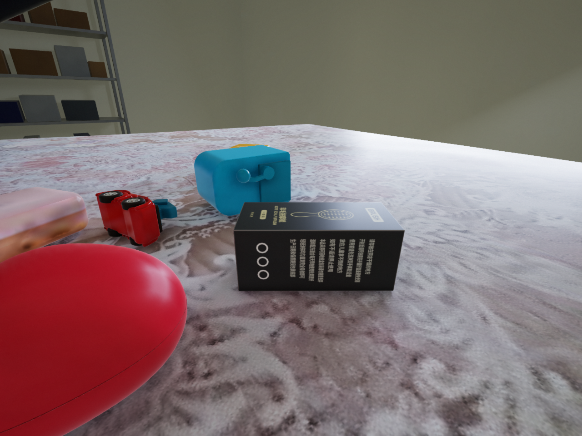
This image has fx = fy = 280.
true length of the black carton:
3.3 in.
width across the black carton:
2.0 in.
camera-nearest of the black carton and the blue pencil sharpener:
The black carton.
